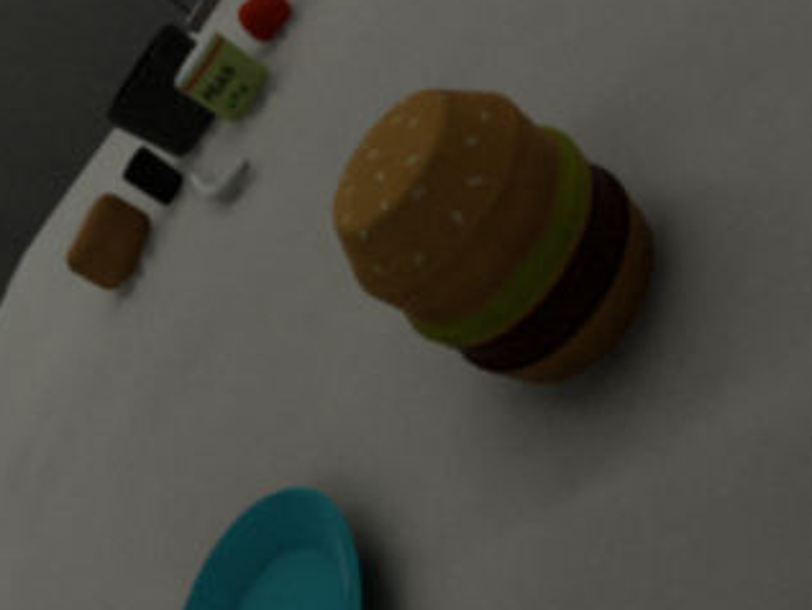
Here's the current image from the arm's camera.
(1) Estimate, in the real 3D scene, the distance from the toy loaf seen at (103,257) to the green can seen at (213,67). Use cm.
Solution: Just about 15.6 cm.
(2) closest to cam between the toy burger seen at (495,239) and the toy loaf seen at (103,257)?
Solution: The toy burger, I think.
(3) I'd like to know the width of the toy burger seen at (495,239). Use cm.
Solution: 6.7 cm, roughly.
